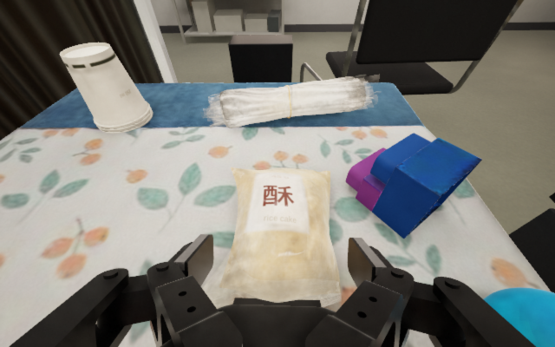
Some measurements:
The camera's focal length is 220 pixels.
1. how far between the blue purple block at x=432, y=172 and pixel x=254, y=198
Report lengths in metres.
My estimate is 0.138 metres.
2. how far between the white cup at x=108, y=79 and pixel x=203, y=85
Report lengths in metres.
My estimate is 0.163 metres.
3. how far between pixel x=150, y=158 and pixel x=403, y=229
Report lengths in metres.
My estimate is 0.290 metres.
